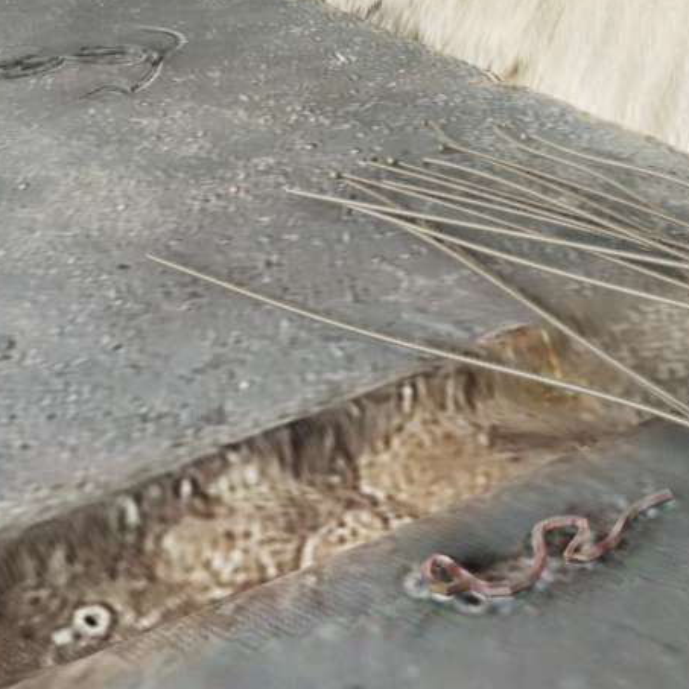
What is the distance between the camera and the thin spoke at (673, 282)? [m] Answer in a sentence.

It's 0.338 m away.

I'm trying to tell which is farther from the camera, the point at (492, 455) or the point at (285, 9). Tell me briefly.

The point at (285, 9), by depth.

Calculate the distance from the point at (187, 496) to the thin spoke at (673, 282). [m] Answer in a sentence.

I'd say 0.155 m.

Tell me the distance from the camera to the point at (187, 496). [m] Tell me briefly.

Maybe 0.287 m.

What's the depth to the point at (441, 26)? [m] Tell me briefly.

Maybe 0.553 m.

